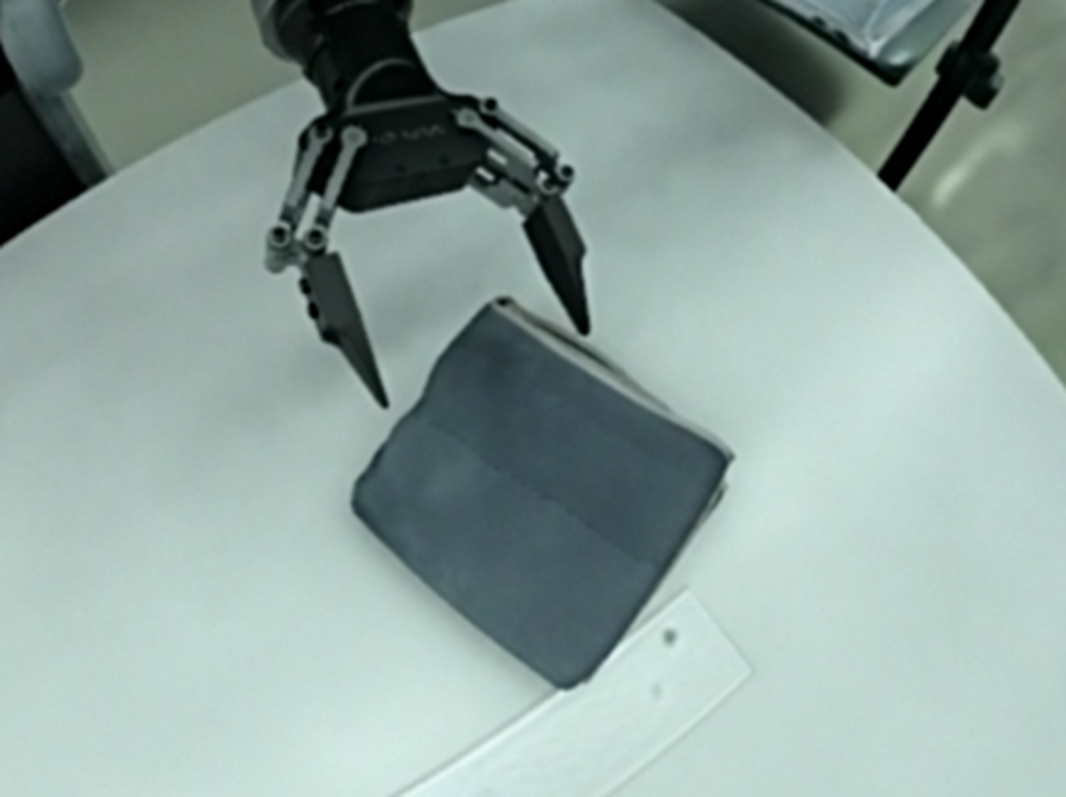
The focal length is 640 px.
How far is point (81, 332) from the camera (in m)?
0.444
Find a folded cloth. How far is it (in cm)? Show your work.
Pixel: (595, 517)
Opposite edges: (416, 401), (662, 581)
Span in the image = sqrt((662 - 416)**2 + (581 - 401)**2) = 305 px
Physical span ~ 17.2 cm
Distance from the camera = focal length * physical span / span in the image = 640 * 17.2 / 305 = 36.1 cm
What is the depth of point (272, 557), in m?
0.375
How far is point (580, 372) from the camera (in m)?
0.383
